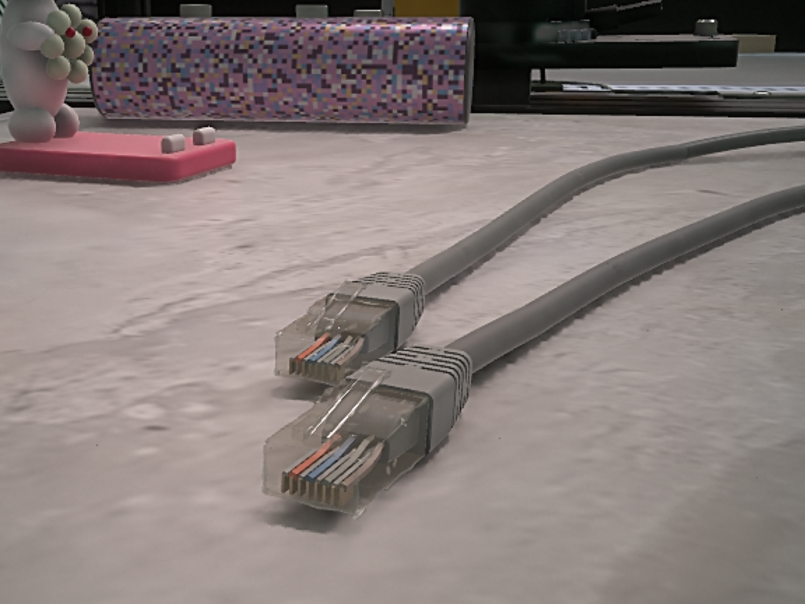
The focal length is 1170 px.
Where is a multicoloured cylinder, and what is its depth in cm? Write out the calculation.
Location: (235, 77)
Endpoints: (281, 18), (281, 121)
Apparent size = 121 - 18 = 103 px
True size ~ 4.3 cm
Depth = focal length * true size / apparent size = 1170 * 4.3 / 103 = 48.8 cm
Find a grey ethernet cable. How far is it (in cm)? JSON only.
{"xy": [382, 408], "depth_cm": 13.8}
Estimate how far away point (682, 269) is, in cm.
24.4
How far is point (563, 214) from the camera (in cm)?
30.4
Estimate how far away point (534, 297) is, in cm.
22.3
